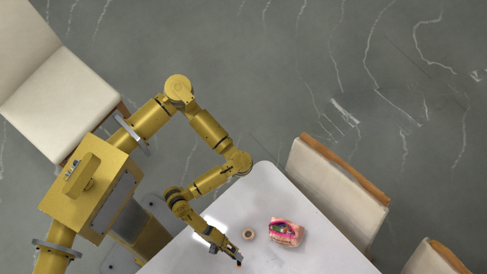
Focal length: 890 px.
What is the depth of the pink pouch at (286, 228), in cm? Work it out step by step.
Real size ≈ 9.7 cm
Edges: (281, 245), (289, 220)
Apparent size = √((289 − 281)² + (245 − 220)²) = 26 px
Distance from the camera = focal length × real size / apparent size = 890 × 9.7 / 26 = 332.0 cm
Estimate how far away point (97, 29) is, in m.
4.662
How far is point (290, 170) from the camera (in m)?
3.496
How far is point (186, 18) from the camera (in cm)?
462.5
